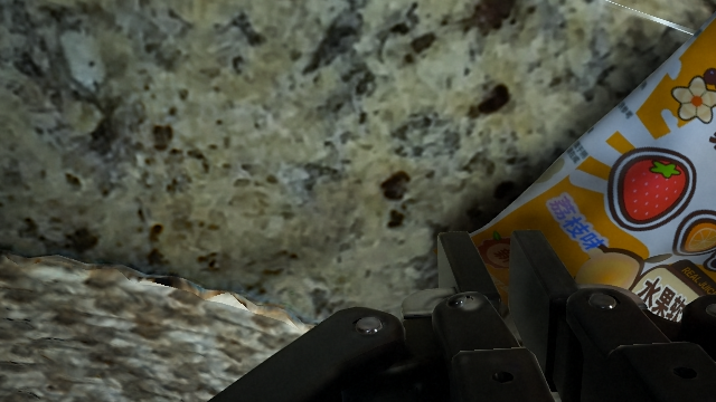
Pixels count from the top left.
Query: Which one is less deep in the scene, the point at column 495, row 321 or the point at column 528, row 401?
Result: The point at column 528, row 401 is closer.
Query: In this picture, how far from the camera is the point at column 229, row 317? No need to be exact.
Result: Roughly 8 inches.
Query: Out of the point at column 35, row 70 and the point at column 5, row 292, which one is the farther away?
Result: The point at column 5, row 292 is farther.
